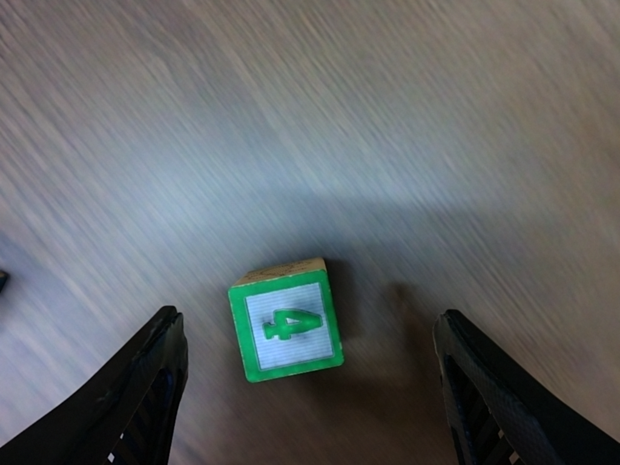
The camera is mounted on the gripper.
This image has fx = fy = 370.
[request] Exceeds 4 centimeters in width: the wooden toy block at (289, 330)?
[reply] No
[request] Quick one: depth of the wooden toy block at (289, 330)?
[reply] 11 centimeters
